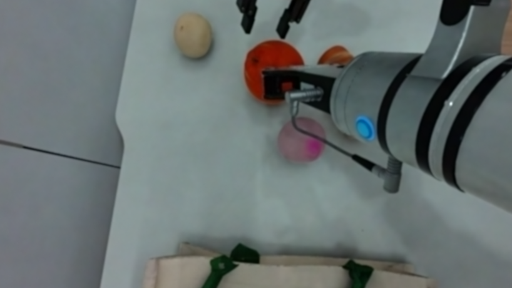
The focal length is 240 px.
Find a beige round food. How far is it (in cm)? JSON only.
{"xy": [184, 36], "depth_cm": 33.8}
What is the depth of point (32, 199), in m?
0.256
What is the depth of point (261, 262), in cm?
29.5
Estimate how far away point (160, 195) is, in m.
0.342
